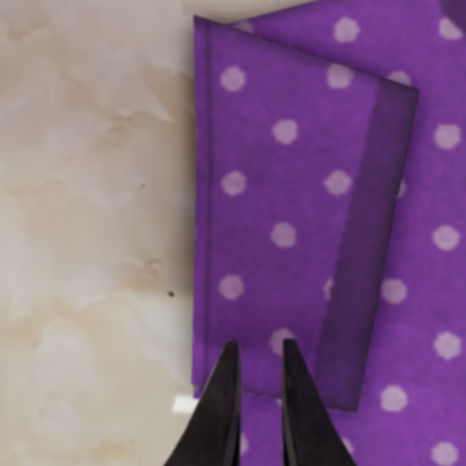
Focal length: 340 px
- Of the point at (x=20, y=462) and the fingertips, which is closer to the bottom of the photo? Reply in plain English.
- The point at (x=20, y=462) is closer to the bottom edge than the fingertips.
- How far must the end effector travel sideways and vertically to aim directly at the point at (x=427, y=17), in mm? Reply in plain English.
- Move 57 mm right and 84 mm up.
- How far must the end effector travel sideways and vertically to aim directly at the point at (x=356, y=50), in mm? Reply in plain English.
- Move 34 mm right and 74 mm up.
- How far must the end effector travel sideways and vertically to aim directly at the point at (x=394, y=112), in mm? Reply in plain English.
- Move 45 mm right and 56 mm up.
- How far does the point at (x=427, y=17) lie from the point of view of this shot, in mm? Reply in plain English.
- Roughly 114 mm.
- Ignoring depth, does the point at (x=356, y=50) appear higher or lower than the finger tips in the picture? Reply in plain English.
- In the picture, the point at (x=356, y=50) appears higher than the finger tips.
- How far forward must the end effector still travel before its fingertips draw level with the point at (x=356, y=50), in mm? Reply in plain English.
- 63 mm in the pointing direction.
